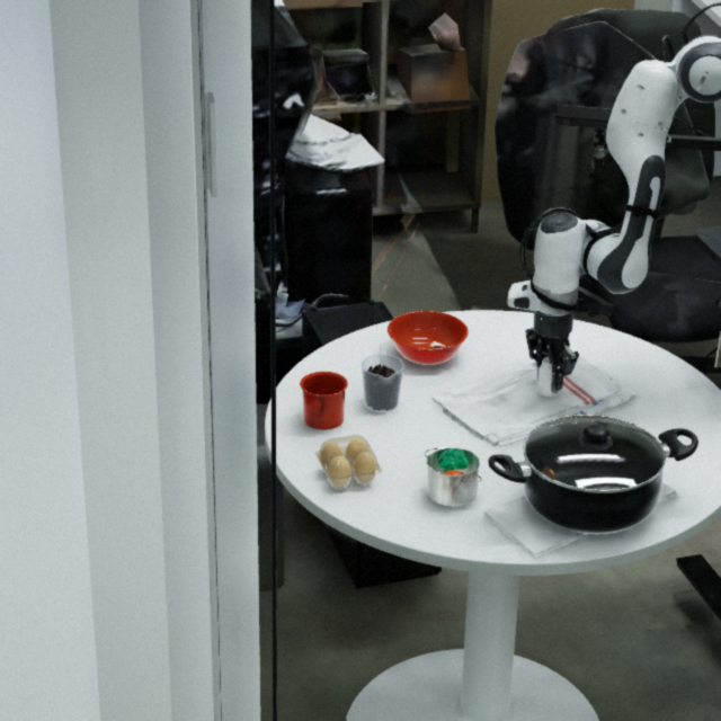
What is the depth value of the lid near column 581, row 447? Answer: 3.22 meters.
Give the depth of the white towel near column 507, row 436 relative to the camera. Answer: 3.49 meters.
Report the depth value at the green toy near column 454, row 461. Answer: 3.30 meters.
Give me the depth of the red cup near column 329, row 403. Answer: 3.48 meters.
